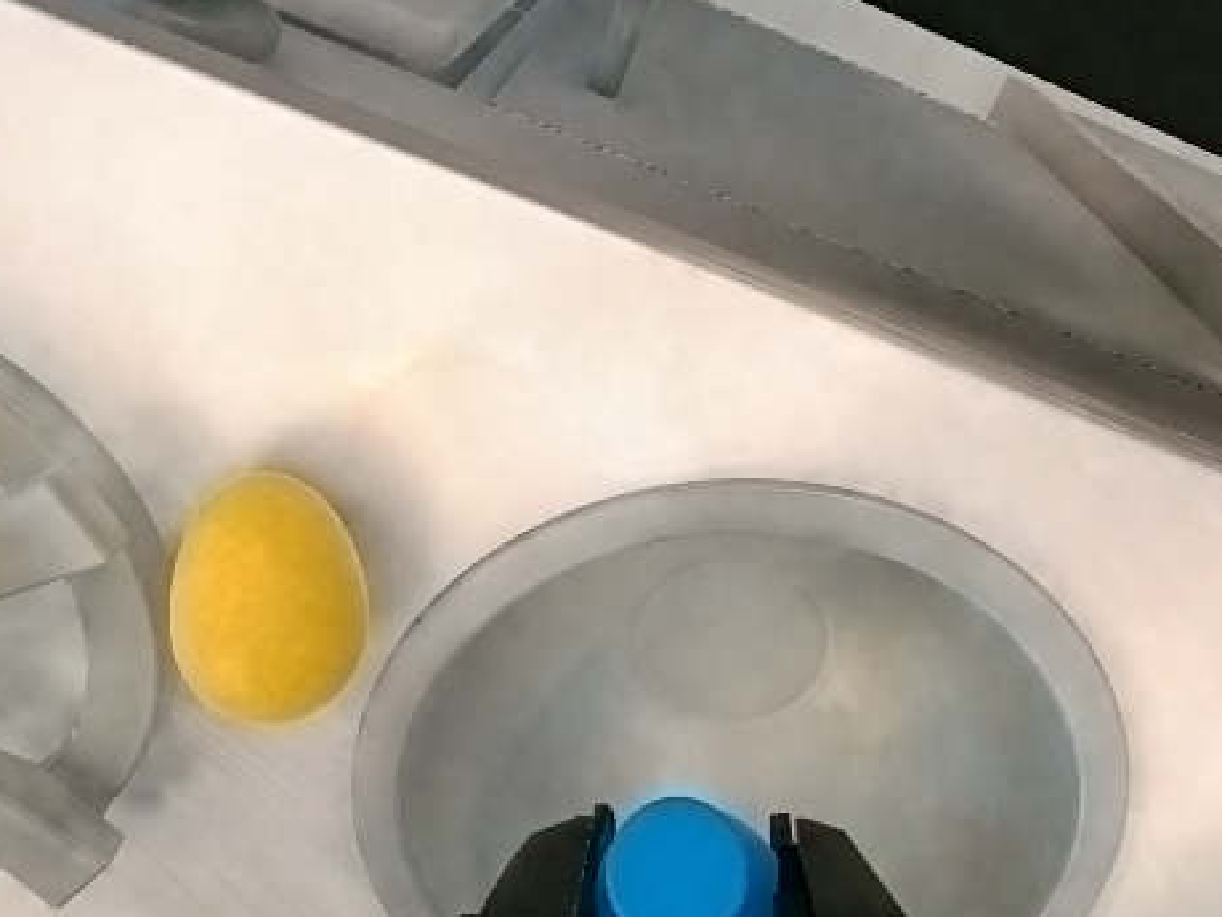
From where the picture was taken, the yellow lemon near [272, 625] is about 20 cm away.
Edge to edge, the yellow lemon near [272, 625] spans 3 cm.
